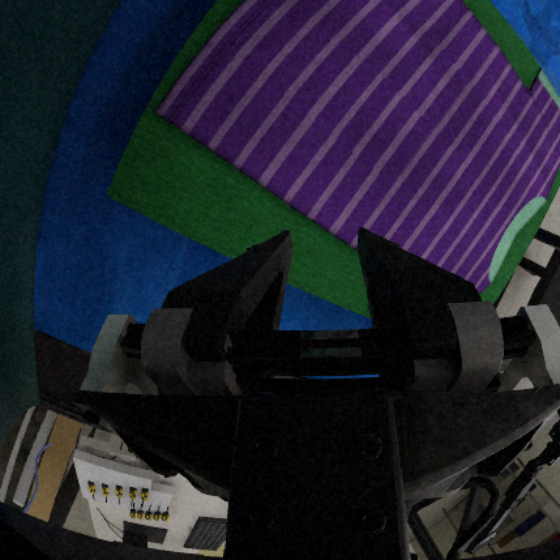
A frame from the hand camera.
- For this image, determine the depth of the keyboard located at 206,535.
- about 0.738 meters
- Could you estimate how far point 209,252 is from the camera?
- about 0.363 meters
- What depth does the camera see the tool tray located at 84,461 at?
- about 0.488 meters
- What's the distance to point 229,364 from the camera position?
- about 0.088 meters
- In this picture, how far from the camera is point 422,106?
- about 0.236 meters
